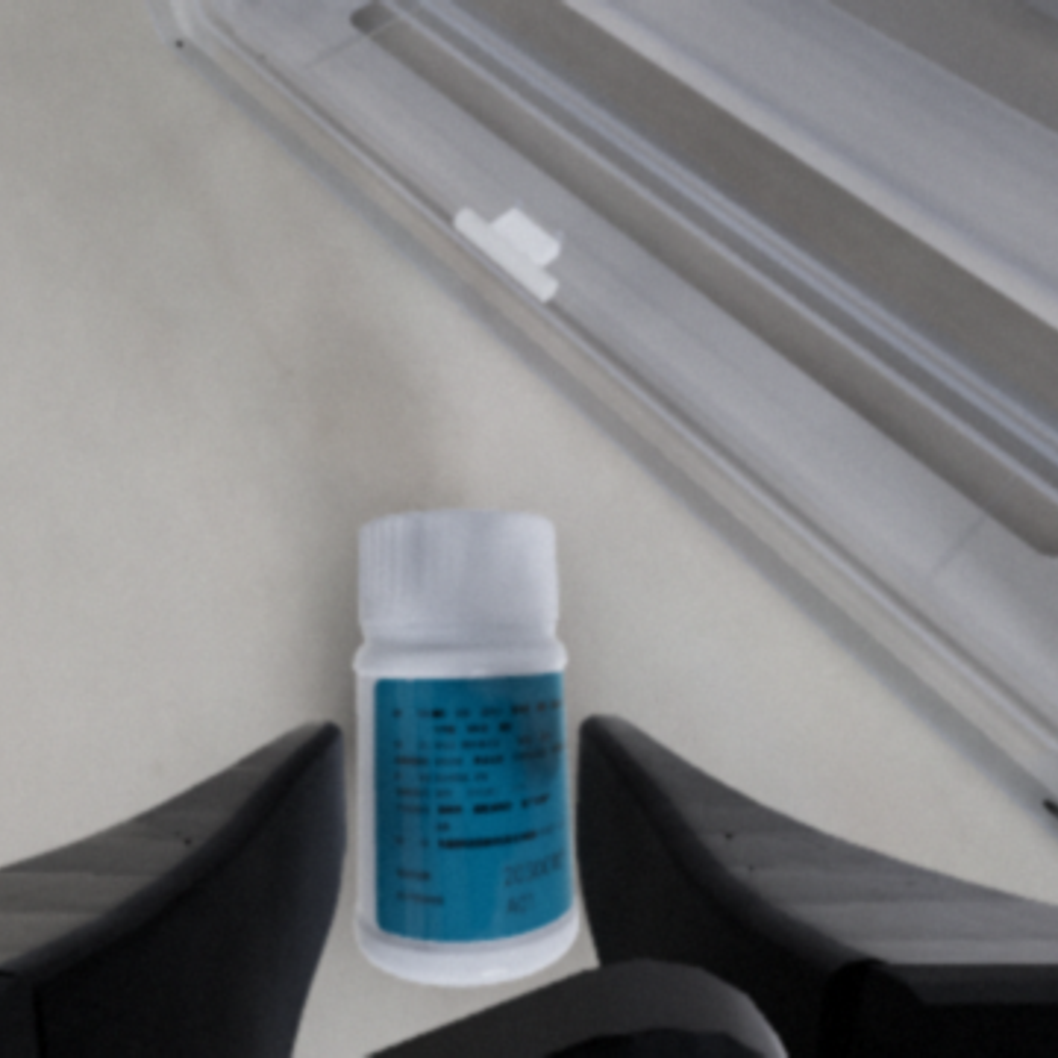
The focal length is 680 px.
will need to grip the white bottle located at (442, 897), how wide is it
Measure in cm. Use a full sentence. The true width of the white bottle located at (442, 897) is 3cm.
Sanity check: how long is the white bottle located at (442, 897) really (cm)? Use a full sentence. The maximum extent of the white bottle located at (442, 897) is roughly 5cm.
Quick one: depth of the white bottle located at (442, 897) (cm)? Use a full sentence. The white bottle located at (442, 897) is at a depth of 10cm.
